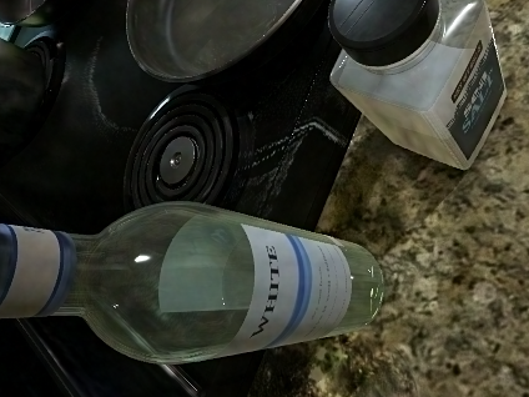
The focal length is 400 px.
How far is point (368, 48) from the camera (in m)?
0.195
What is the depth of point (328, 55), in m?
0.348
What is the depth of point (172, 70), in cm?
43.3
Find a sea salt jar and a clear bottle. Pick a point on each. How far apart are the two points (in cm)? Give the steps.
Sea salt jar: at (449, 117), depth: about 23.7 cm
Clear bottle: at (290, 290), depth: about 20.6 cm
Offset in the image plane: about 13.3 cm
Depth offset = 23.7 - 20.6 = 3.1 cm
Straight-line distance = sqrt(offset in the image plane^2 + depth offset^2) = sqrt(13.3^2 + 3.1^2) = 13.7 cm
